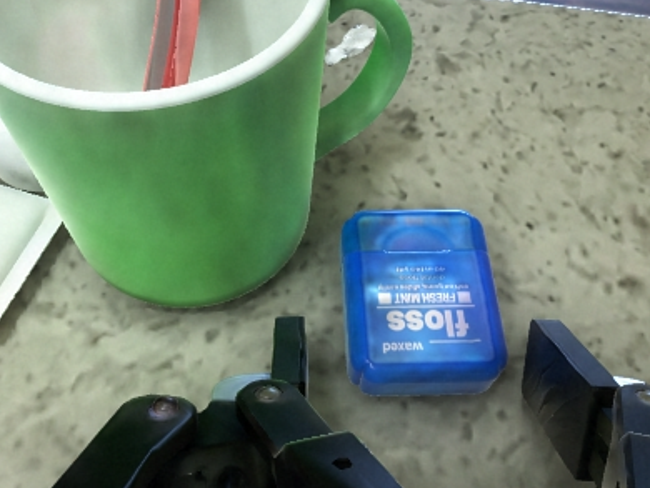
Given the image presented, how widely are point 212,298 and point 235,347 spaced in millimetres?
15

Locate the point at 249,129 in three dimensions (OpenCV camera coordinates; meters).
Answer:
(-0.015, -0.022, 0.129)

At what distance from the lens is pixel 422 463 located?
166 mm

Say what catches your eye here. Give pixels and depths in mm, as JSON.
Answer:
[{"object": "red toothbrush", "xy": [170, 45], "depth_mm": 157}, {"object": "small white crumpled scrap", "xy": [362, 40], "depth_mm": 247}, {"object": "blue floss case", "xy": [407, 345], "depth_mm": 166}]

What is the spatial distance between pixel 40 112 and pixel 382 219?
9.7 cm

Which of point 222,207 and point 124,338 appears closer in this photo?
point 222,207

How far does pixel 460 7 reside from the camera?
0.263m

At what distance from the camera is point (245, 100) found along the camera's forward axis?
12.2 cm

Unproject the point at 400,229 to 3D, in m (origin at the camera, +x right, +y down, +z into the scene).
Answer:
(0.021, -0.004, 0.185)

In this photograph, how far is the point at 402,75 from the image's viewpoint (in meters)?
0.181

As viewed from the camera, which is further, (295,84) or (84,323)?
(84,323)

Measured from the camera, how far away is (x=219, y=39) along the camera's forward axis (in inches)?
7.42

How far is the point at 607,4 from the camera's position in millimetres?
1613

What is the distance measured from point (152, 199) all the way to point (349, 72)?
12.5 centimetres

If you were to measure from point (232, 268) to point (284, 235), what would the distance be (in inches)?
0.66

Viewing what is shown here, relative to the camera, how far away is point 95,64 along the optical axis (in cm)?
18.3

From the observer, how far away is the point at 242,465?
11.5 centimetres

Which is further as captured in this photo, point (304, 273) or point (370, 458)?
point (304, 273)
